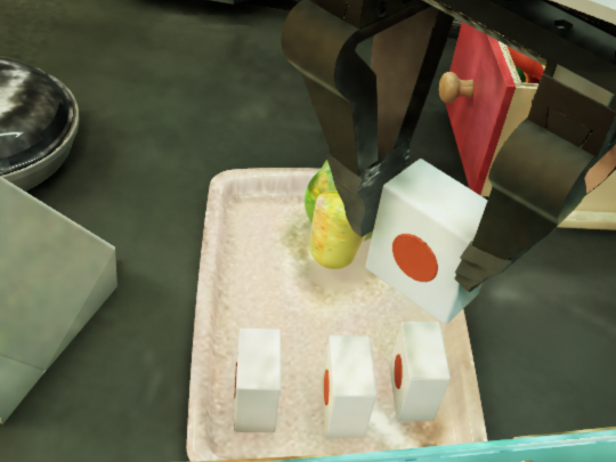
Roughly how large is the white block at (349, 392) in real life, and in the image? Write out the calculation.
Real span ≈ 5.1 cm
Edges: (349, 335), (349, 438)
Span in the image = 438 - 335 = 103 px
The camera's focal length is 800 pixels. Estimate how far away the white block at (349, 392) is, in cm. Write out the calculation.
Depth = focal length × real span / span in the image = 800 × 5.1 / 103 = 39.6 cm
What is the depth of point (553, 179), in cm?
18.0
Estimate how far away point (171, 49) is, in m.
0.614
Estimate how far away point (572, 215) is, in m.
0.529
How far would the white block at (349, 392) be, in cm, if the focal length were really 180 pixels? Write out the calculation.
Depth = focal length × real span / span in the image = 180 × 5.1 / 103 = 8.9 cm
